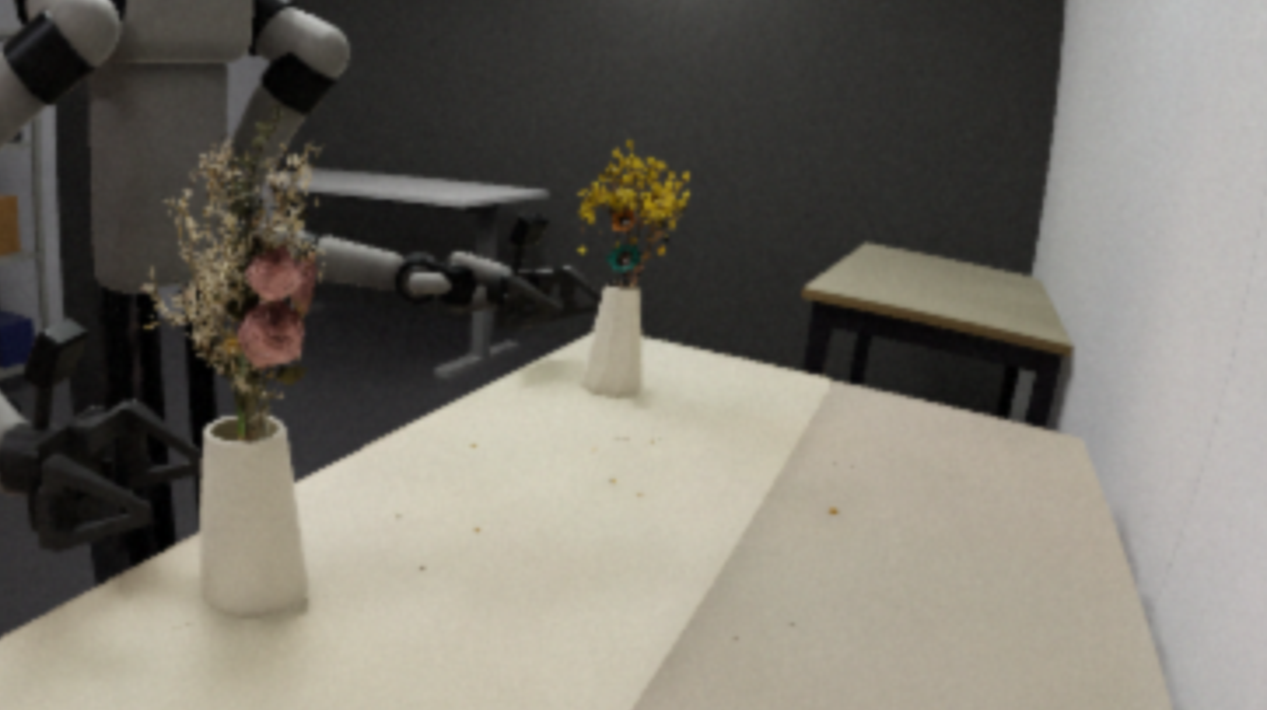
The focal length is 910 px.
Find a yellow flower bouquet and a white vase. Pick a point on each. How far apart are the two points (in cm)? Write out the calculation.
Yellow flower bouquet: pixel (624, 257), depth ≈ 106.9 cm
White vase: pixel (257, 536), depth ≈ 59.4 cm
Difference across the image ≈ 42.4 cm
Depth difference = 106.9 - 59.4 = 47.5 cm
Total distance = √(difference across the image² + depth difference²) = √(42.4² + 47.5²) = 63.7 cm
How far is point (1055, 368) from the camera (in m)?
1.78
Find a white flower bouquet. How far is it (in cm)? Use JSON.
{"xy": [264, 330], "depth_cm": 48.9}
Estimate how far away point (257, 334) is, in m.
0.49
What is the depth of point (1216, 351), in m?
0.74
